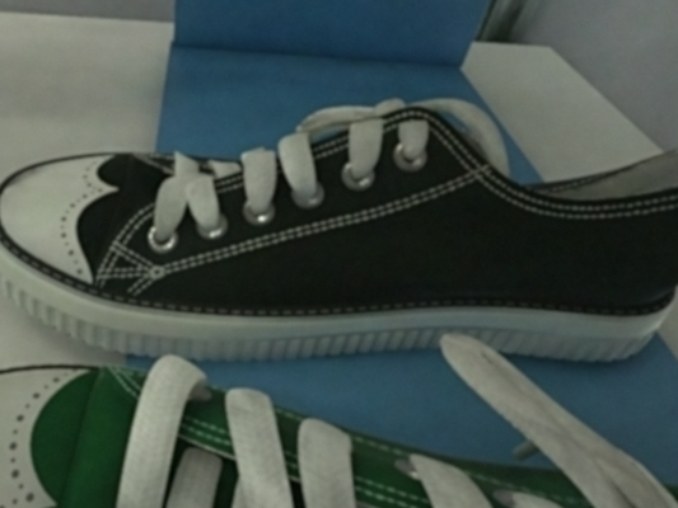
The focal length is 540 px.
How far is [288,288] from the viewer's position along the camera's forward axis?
189mm

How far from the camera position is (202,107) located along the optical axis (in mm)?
301

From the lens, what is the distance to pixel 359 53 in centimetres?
37.5

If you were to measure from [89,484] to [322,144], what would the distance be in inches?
4.62

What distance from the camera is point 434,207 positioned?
0.193 metres

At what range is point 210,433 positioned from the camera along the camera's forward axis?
5.00 inches

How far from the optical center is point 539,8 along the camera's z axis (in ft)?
1.647

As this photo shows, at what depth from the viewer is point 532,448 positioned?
159mm

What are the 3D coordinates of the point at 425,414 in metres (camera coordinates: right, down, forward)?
(0.022, 0.049, 0.213)

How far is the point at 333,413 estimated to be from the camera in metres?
0.203

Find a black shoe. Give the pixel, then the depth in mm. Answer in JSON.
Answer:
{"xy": [583, 282], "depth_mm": 216}

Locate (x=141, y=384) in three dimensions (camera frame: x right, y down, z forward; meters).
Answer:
(-0.051, 0.032, 0.138)
